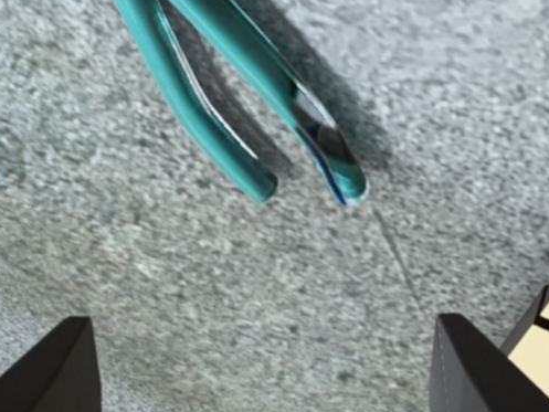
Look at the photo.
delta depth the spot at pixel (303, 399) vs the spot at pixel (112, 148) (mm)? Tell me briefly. The spot at pixel (303, 399) is farther by 105mm.
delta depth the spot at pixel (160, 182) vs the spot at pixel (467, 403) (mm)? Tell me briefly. The spot at pixel (160, 182) is farther by 309mm.
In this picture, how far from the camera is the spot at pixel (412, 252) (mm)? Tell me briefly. It's about 368mm away.
